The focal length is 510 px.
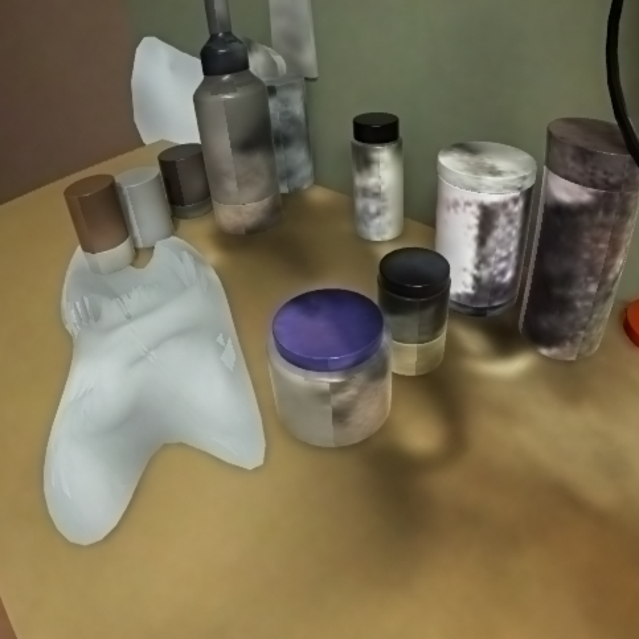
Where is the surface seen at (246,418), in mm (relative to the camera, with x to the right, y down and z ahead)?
(-52, 72, 360)

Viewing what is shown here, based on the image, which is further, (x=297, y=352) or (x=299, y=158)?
(x=299, y=158)

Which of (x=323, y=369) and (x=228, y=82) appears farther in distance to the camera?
(x=228, y=82)

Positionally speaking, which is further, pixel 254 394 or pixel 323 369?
pixel 254 394

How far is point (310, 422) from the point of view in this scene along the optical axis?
327mm

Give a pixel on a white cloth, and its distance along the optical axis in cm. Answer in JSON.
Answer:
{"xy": [158, 386], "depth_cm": 37.6}

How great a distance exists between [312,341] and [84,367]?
0.222 metres

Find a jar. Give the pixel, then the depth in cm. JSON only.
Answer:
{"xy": [418, 303], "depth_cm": 34.2}

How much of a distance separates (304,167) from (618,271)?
0.433 metres

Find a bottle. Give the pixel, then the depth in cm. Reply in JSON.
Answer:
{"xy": [226, 111], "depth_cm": 48.8}

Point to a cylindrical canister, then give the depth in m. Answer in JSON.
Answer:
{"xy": [487, 253], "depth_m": 0.393}

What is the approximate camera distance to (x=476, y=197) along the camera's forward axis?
1.202ft

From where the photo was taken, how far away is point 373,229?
0.539 m

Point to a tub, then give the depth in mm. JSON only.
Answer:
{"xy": [322, 386], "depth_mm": 302}

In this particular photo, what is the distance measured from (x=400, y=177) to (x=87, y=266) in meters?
0.363

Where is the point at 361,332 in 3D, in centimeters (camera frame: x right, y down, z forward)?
(2.6, 0.8, 31.1)

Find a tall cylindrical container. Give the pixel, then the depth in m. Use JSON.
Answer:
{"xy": [611, 185], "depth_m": 0.284}

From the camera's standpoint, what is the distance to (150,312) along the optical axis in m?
0.453

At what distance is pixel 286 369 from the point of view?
0.310 meters

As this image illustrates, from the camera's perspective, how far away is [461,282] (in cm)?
42.0

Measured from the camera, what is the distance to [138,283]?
1.690ft

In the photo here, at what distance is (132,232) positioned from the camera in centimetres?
56.3

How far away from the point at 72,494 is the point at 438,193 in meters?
0.360
